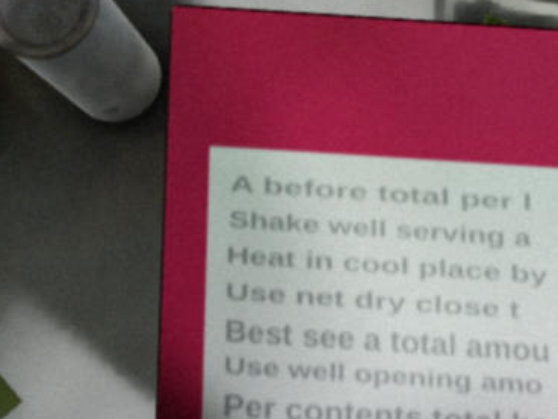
the small white capped container located at (94, 71) z distance from camera (cm) = 34.9
the pink box located at (303, 295) z distance from camera (cm) = 13.1
point (386, 192) z distance from camera (cm) = 13.2
point (265, 18) z distance from camera (cm) = 14.0
point (357, 257) z distance from camera (cm) = 13.1
point (360, 401) z distance from camera (cm) = 12.7
